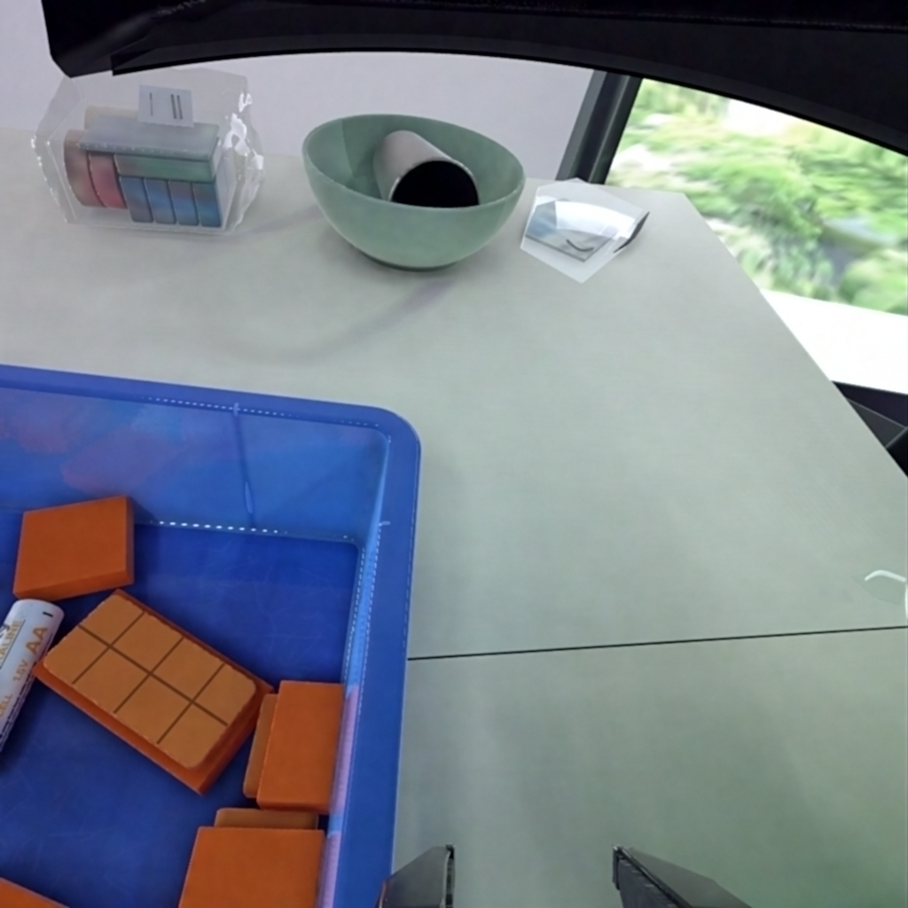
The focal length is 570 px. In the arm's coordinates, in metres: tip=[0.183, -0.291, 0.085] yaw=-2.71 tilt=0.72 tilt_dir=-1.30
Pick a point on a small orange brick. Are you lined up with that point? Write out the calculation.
Small orange brick: pixel (288, 731)
Going straight down, the gripper lands at: (446, 902)
Error right in the image: about -0.049 m
Error up in the image: about 0.037 m
Image right, in the arm's axes = (cos(yaw), sin(yaw)) = (cos(-2.71), sin(-2.71)) = (-0.908, -0.418)
Image up, in the arm's axes = (-sin(yaw), cos(yaw)) = (0.418, -0.908)
Move = error right * image right + error up * image up = -0.049 * (-0.908, -0.418) + 0.037 * (0.418, -0.908) = (0.060, -0.013) m
Target = tip + move = (0.183, -0.291) + (0.060, -0.013) = (0.243, -0.304) m
Distance to move = sqrt(0.060^2 + (-0.013)^2) = 0.061 m
Lined up (within 0.02 m)? 0.061 >= 0.02, so no
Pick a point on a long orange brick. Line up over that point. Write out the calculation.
Long orange brick: pixel (132, 656)
Going straight down, the gripper lands at: (446, 902)
Error right in the image: about -0.099 m
Error up in the image: about 0.057 m
Image right, in the arm's axes = (cos(yaw), sin(yaw)) = (cos(-2.71), sin(-2.71)) = (-0.908, -0.418)
Image up, in the arm's axes = (-sin(yaw), cos(yaw)) = (0.418, -0.908)
Move = error right * image right + error up * image up = -0.099 * (-0.908, -0.418) + 0.057 * (0.418, -0.908) = (0.114, -0.010) m
Target = tip + move = (0.183, -0.291) + (0.114, -0.010) = (0.297, -0.301) m
Distance to move = sqrt(0.114^2 + (-0.010)^2) = 0.114 m
Lined up before moving (within 0.02 m)? 0.114 >= 0.02, so no
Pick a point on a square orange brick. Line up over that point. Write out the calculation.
Square orange brick: pixel (79, 562)
Going straight down, the gripper lands at: (446, 902)
Error right in the image: about -0.126 m
Error up in the image: about 0.087 m
Image right, in the arm's axes = (cos(yaw), sin(yaw)) = (cos(-2.71), sin(-2.71)) = (-0.908, -0.418)
Image up, in the arm's axes = (-sin(yaw), cos(yaw)) = (0.418, -0.908)
Move = error right * image right + error up * image up = -0.126 * (-0.908, -0.418) + 0.087 * (0.418, -0.908) = (0.151, -0.026) m
Target = tip + move = (0.183, -0.291) + (0.151, -0.026) = (0.334, -0.317) m
Distance to move = sqrt(0.151^2 + (-0.026)^2) = 0.153 m
Lined up before moving (within 0.02 m)? 0.153 >= 0.02, so no
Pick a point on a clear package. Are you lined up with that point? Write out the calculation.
Clear package: pixel (113, 159)
Going straight down, the gripper lands at: (446, 902)
Error right in the image: about -0.200 m
Error up in the image: about 0.328 m
Image right, in the arm's axes = (cos(yaw), sin(yaw)) = (cos(-2.71), sin(-2.71)) = (-0.908, -0.418)
Image up, in the arm's axes = (-sin(yaw), cos(yaw)) = (0.418, -0.908)
Move = error right * image right + error up * image up = -0.200 * (-0.908, -0.418) + 0.328 * (0.418, -0.908) = (0.319, -0.214) m
Target = tip + move = (0.183, -0.291) + (0.319, -0.214) = (0.502, -0.505) m
Distance to move = sqrt(0.319^2 + (-0.214)^2) = 0.384 m
Lined up (within 0.02 m)? 0.384 >= 0.02, so no
